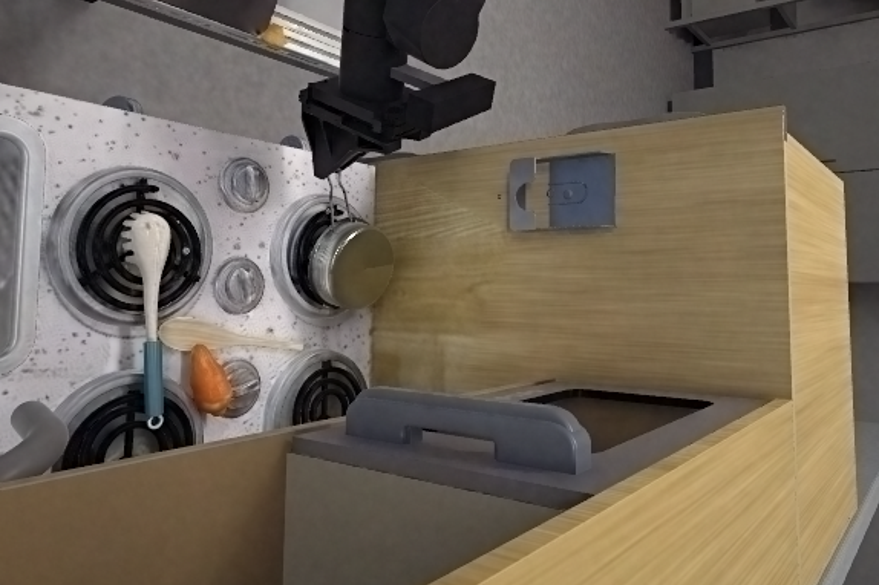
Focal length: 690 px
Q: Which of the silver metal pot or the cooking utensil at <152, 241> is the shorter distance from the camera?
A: the cooking utensil
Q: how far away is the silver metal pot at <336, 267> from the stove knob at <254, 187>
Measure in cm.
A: 10.7 centimetres
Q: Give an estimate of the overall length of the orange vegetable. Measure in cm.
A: 6.5 centimetres
